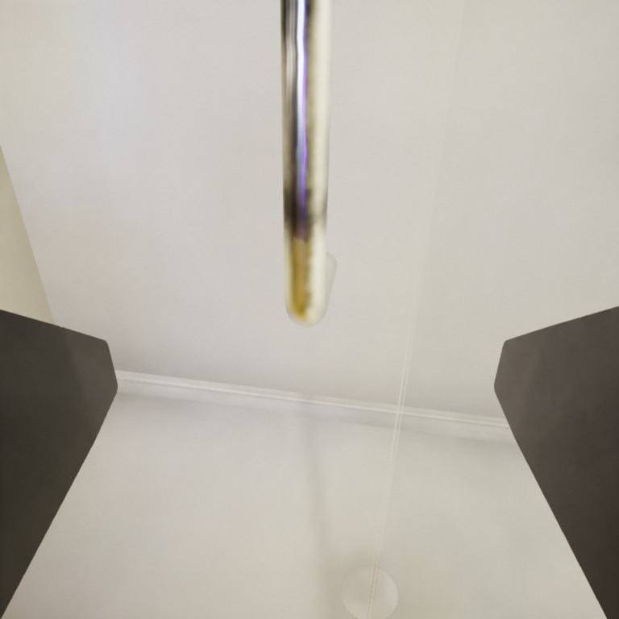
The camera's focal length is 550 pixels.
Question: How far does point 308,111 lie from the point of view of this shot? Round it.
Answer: The depth is 0.20 m.

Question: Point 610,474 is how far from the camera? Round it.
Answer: 0.07 m from the camera.

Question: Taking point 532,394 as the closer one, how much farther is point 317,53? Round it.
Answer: About 0.10 m.

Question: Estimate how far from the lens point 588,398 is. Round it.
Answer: Somewhere near 0.07 m.

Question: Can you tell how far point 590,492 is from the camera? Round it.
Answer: I'd say 0.07 m.

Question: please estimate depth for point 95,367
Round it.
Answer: Approximately 0.10 m.

